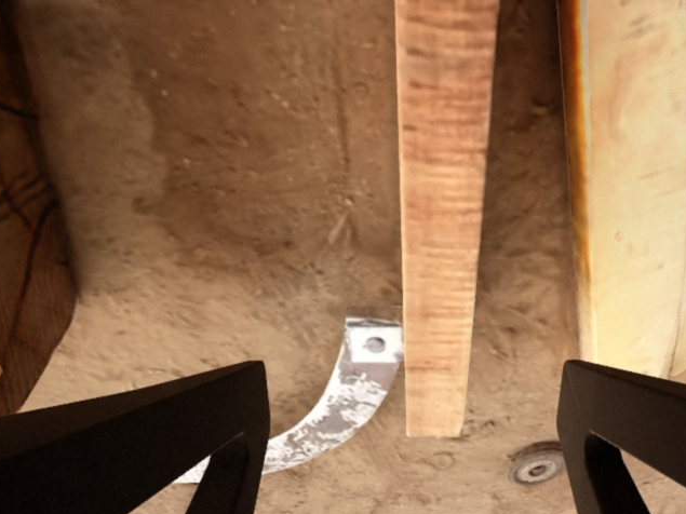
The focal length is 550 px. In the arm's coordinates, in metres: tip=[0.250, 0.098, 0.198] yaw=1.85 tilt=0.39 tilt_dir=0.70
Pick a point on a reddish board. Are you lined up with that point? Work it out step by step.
Reddish board: at (436, 217)
Going straight down, the gripper lands at: (333, 48)
Gap right in the picture: about 0.025 m
Gap up in the picture: about -0.024 m
Picture right, in the arm's axes = (cos(yaw), sin(yaw)) = (cos(1.85), sin(1.85)) = (-0.276, 0.961)
Picture up, in the arm's axes = (-sin(yaw), cos(yaw)) = (-0.961, -0.276)
Move = gap right * picture right + gap up * picture up = 0.025 * (-0.276, 0.961) + (-0.024) * (-0.961, -0.276) = (0.016, 0.031) m
New position = tip + move = (0.250, 0.098) + (0.016, 0.031) = (0.266, 0.129) m
Length of the move = sqrt(0.016^2 + 0.031^2) = 0.035 m
Lined up (within 0.02 m)? 0.035 >= 0.02, so no
